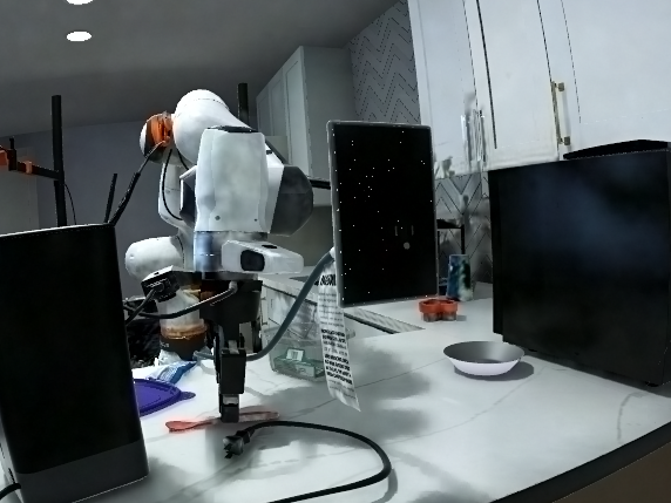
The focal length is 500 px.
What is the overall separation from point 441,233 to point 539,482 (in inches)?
69.55

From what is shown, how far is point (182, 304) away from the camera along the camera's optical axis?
114.7 centimetres

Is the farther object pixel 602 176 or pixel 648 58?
pixel 648 58

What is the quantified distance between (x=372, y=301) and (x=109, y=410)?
0.269 metres

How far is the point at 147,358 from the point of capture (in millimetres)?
1297

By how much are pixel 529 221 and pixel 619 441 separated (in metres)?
0.421

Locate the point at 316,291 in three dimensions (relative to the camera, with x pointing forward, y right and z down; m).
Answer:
(1.832, -0.072, 0.147)

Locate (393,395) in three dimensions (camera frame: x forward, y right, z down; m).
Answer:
(0.663, 0.082, 0.198)

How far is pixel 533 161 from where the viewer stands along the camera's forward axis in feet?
3.799

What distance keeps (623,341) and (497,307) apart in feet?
0.922

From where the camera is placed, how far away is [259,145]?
566mm

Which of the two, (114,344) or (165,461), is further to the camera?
(165,461)

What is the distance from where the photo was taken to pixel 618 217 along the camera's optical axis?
626mm

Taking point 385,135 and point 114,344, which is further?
point 114,344

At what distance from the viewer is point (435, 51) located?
1.508m

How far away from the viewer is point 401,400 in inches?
25.30

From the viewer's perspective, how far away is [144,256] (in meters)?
1.093
